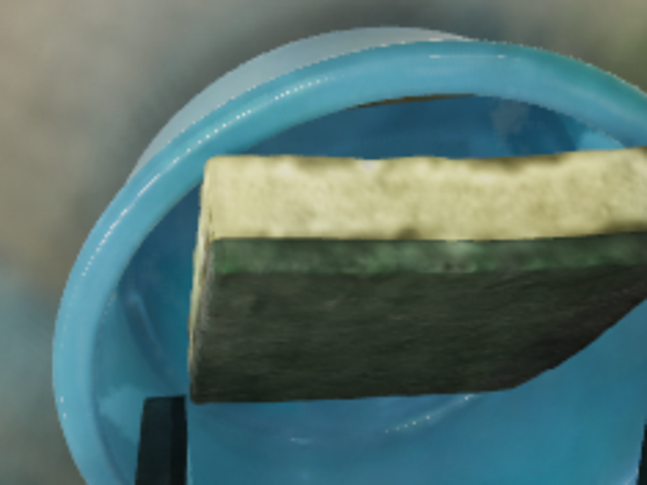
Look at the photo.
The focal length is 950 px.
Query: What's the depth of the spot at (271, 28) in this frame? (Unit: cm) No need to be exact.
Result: 18
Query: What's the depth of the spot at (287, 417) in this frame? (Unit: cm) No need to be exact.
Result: 22
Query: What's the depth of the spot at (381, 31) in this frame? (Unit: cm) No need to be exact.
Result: 17
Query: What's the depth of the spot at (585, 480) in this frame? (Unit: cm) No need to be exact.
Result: 20
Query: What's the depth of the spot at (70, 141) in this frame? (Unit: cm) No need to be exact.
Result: 18
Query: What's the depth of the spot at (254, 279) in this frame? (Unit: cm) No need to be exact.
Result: 13
